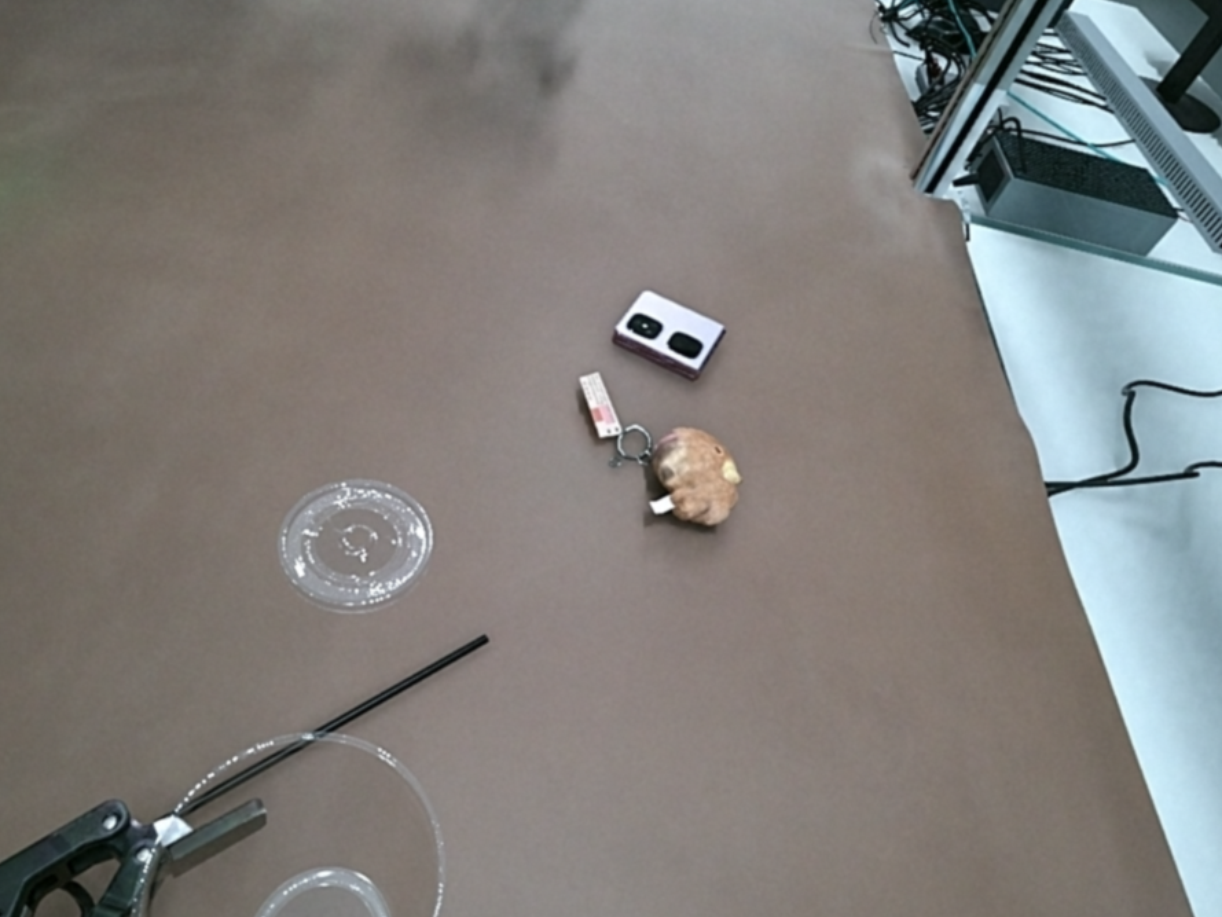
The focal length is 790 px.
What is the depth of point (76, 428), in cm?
55.9
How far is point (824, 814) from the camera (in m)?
0.48
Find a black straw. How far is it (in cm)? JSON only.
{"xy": [384, 696], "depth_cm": 47.1}
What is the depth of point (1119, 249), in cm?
104.7
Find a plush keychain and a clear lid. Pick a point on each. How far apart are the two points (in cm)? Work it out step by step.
Plush keychain: pixel (685, 457), depth ≈ 58.7 cm
Clear lid: pixel (329, 578), depth ≈ 51.1 cm
Difference in the image plane ≈ 25.3 cm
Depth difference = 58.7 - 51.1 = 7.6 cm
Straight-line distance = √(difference in the image plane² + depth difference²) = √(25.3² + 7.6²) = 26.4 cm
